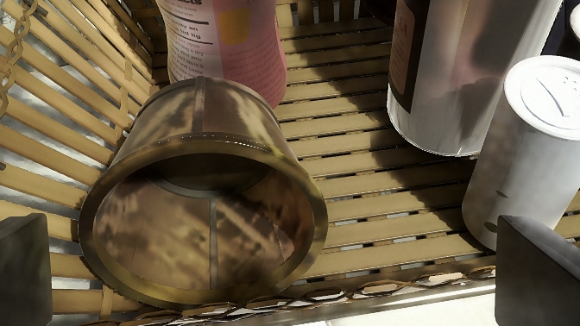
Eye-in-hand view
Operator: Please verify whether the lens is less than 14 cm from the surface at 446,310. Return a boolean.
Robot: False
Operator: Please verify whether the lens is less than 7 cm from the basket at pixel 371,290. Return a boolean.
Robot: False
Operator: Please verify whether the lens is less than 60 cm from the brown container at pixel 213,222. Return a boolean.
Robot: True
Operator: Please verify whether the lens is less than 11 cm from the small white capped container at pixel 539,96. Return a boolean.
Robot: False
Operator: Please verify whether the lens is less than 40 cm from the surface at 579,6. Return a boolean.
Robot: True
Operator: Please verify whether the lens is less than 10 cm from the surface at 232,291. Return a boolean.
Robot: False
